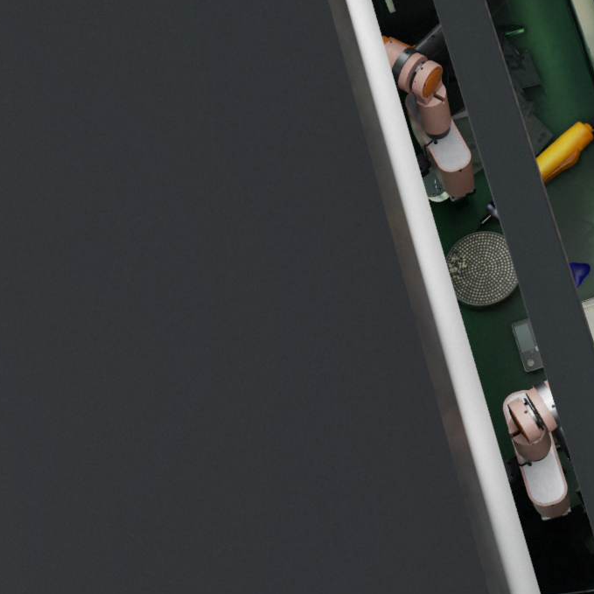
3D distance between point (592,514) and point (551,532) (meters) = 0.8
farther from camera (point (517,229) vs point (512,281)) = point (512,281)
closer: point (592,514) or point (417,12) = point (592,514)
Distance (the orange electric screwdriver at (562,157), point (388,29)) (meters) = 0.4
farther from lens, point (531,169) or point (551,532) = point (551,532)
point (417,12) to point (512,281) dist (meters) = 0.5
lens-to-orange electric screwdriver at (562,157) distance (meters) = 2.4
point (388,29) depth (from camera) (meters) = 2.6
